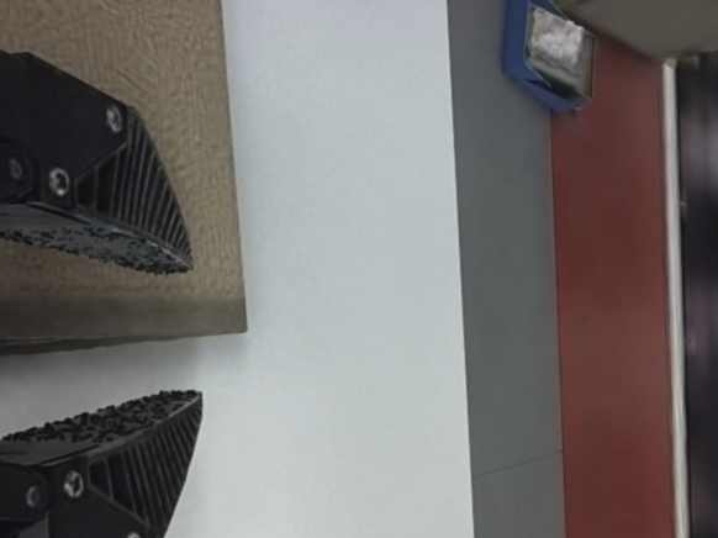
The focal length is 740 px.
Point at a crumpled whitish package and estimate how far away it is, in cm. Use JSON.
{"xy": [564, 48], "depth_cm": 183.4}
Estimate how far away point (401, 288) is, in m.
0.316
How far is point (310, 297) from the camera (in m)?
0.276
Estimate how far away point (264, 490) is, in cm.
26.0
